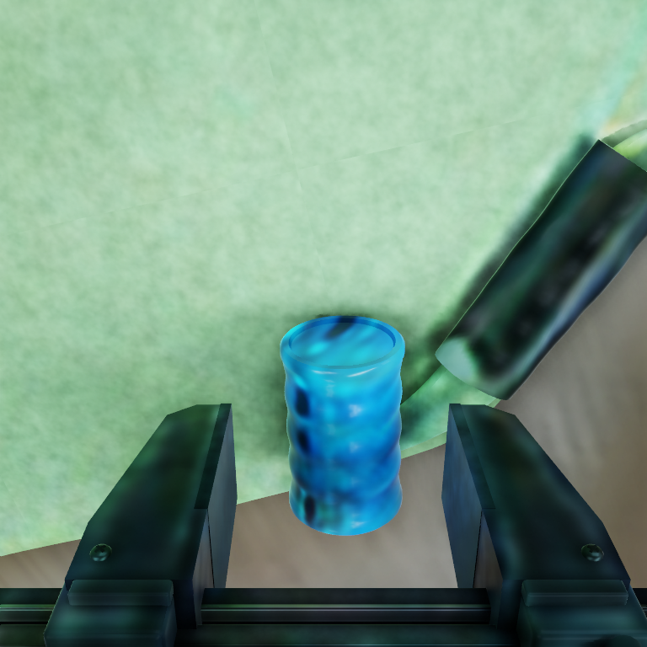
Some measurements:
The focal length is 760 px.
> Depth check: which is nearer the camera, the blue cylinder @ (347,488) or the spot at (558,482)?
The spot at (558,482).
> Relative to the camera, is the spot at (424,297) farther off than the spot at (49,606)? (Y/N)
Y.
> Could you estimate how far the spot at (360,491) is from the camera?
13.7 cm.
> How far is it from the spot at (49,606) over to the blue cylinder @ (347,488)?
5.4 cm.
